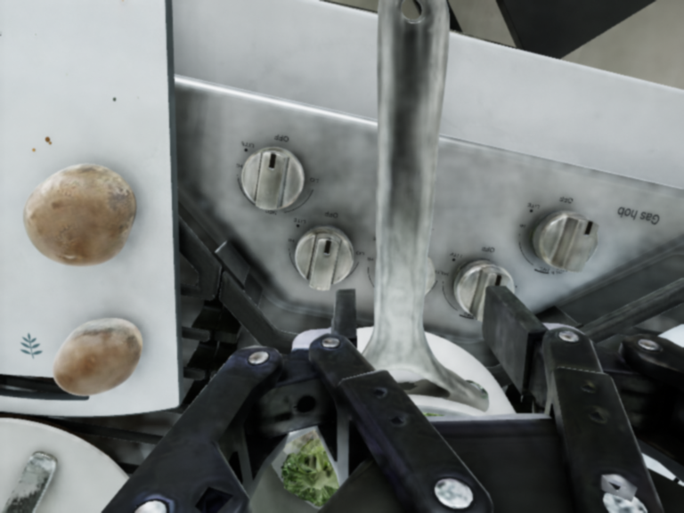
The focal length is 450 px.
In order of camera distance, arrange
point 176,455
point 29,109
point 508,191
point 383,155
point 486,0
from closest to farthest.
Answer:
point 176,455 < point 383,155 < point 29,109 < point 508,191 < point 486,0

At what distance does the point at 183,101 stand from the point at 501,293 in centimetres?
26.4

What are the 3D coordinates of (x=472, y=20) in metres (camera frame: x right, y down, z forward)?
(0.334, -0.603, 1.153)

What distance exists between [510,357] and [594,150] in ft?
0.866

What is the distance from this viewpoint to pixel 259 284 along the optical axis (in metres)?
0.381

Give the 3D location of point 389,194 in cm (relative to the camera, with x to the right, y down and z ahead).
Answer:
(1.9, -2.5, 18.4)

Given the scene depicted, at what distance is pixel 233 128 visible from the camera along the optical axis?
0.324m

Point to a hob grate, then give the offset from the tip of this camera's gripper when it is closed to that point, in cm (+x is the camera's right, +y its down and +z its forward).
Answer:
(191,249), offset (-13.4, -2.4, 14.3)

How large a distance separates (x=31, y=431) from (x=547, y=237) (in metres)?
0.412

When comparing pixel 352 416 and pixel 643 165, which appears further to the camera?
pixel 643 165

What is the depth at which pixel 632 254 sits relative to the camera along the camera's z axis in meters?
0.357

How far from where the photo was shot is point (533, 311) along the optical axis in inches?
14.48

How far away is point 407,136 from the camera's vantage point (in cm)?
17.3

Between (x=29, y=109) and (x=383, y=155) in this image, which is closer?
(x=383, y=155)

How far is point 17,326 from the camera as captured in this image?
1.060ft

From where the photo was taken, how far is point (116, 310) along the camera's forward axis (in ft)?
1.049

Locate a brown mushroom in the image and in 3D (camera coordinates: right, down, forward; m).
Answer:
[68, 209], at (-0.150, -0.026, 0.247)

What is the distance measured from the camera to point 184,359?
41.8cm

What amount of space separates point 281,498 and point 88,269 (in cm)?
22.7
